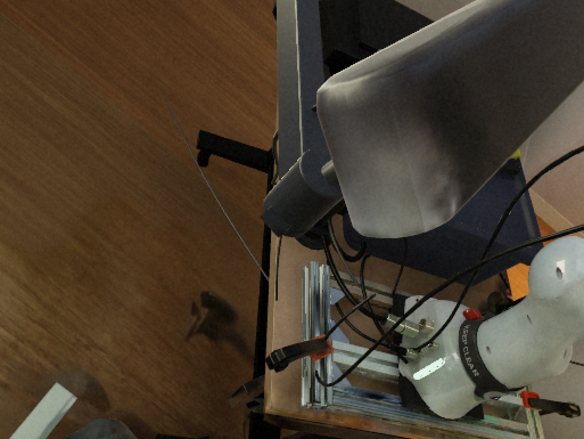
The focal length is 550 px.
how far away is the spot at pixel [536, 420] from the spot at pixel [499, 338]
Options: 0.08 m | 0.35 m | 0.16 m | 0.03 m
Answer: 0.35 m
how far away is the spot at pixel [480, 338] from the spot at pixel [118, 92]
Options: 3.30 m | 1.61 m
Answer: 1.61 m
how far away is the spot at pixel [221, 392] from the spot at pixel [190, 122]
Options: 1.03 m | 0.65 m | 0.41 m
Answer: 1.03 m
